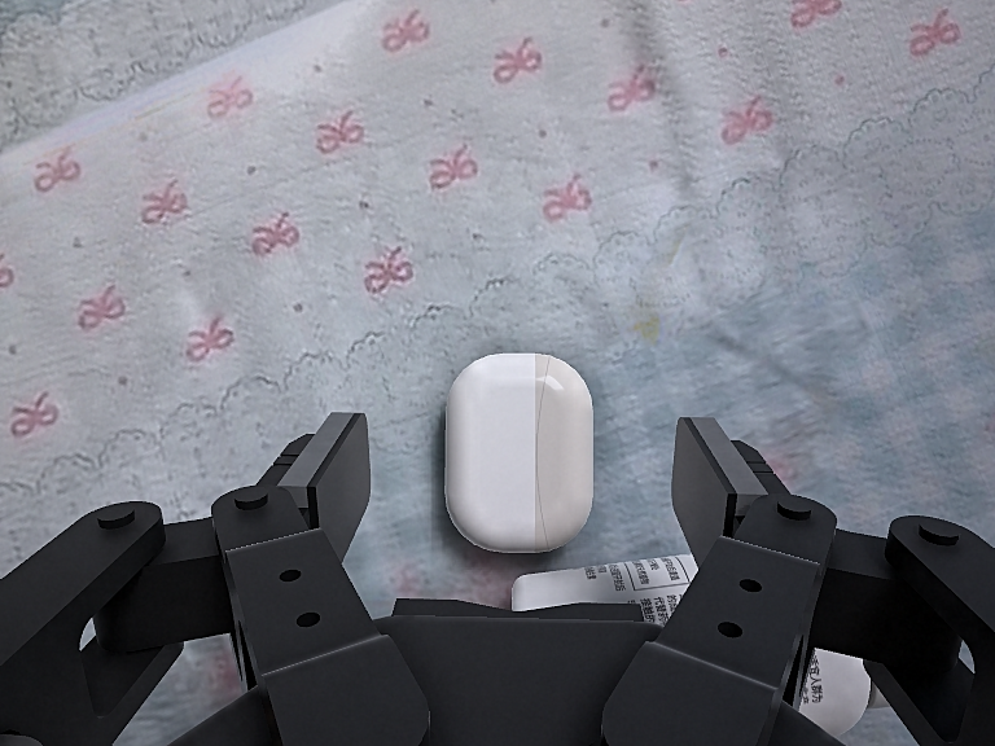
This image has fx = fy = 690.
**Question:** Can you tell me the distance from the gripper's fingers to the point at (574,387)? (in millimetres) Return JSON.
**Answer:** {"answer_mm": 46}

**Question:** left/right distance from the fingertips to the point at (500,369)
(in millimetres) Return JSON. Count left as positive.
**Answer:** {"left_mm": 6}

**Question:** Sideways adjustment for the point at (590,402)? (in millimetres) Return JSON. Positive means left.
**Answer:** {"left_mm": -20}

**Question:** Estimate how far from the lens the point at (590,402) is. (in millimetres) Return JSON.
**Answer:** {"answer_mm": 198}

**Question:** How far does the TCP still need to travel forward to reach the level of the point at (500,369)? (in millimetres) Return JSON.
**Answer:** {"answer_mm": 45}

